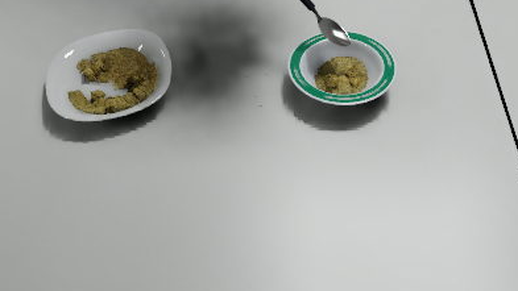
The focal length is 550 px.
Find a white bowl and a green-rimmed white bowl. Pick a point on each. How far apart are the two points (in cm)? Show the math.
White bowl: pixel (62, 71), depth: about 95.8 cm
Green-rimmed white bowl: pixel (306, 50), depth: about 90.5 cm
Offset across the image: about 41.4 cm
Depth offset = 95.8 - 90.5 = 5.3 cm
Distance = sqrt(offset across the image^2 + depth offset^2) = sqrt(41.4^2 + 5.3^2) = 41.7 cm
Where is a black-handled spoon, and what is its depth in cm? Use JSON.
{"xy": [330, 26], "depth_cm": 88.0}
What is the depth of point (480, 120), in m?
0.83
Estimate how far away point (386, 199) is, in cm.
76.0
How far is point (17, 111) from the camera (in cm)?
94.7
